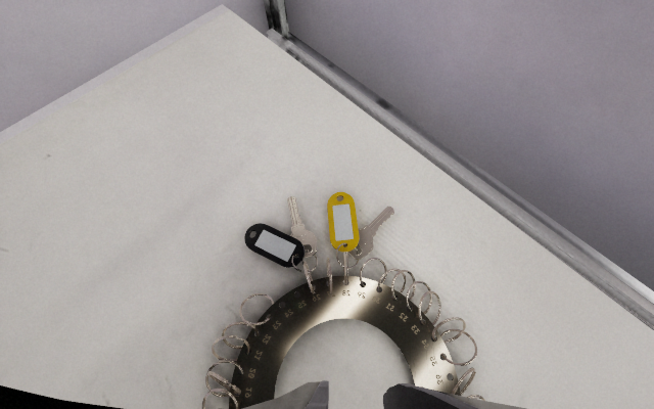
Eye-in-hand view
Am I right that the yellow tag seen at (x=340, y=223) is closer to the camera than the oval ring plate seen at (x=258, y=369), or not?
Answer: No.
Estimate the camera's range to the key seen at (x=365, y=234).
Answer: The key seen at (x=365, y=234) sits about 197 millimetres away.
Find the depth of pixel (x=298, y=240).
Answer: It's 192 millimetres away.
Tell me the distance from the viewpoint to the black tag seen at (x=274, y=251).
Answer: 192 millimetres, roughly.
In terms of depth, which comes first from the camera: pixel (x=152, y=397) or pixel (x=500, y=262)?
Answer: It looks like pixel (x=152, y=397) is nearer.
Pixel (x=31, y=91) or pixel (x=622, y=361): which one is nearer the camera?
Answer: pixel (x=622, y=361)
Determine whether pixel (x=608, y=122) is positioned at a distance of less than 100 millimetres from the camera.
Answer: No.
